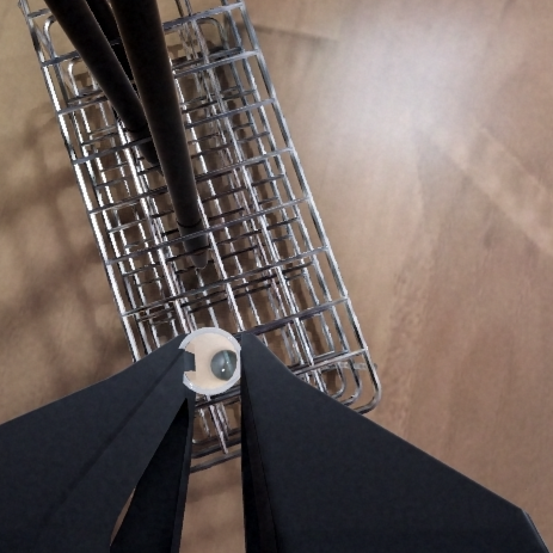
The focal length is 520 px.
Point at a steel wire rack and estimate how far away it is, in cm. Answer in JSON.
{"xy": [315, 367], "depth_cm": 14.4}
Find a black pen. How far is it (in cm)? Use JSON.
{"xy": [129, 10], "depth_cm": 8.6}
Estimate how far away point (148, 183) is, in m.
0.199
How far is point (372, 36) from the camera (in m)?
0.215
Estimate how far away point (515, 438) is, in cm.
19.7
